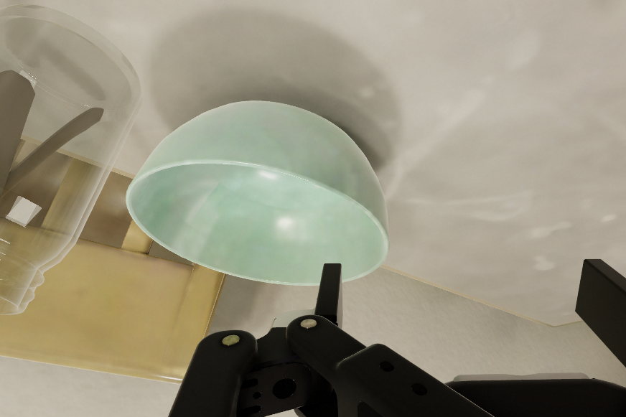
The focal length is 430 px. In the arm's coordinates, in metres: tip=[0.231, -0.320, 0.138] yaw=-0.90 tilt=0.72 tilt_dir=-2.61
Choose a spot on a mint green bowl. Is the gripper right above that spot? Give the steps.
Mint green bowl: at (229, 170)
Going straight down, the gripper lands at: (455, 70)
Gap right in the image ≈ -0.143 m
Gap up in the image ≈ -0.085 m
Image right, in the arm's axes = (cos(yaw), sin(yaw)) = (cos(-0.90), sin(-0.90)) = (0.622, -0.783)
Image up, in the arm's axes = (-sin(yaw), cos(yaw)) = (0.783, 0.622)
Move = gap right × image right + gap up × image up = -0.143 × (0.622, -0.783) + (-0.085) × (0.783, 0.622) = (-0.156, 0.059) m
New position = tip + move = (0.231, -0.320) + (-0.156, 0.059) = (0.075, -0.261) m
Distance to move = √((-0.156)² + 0.059²) = 0.167 m
Lined up (within 0.02 m)? 0.167 ≥ 0.02, so no
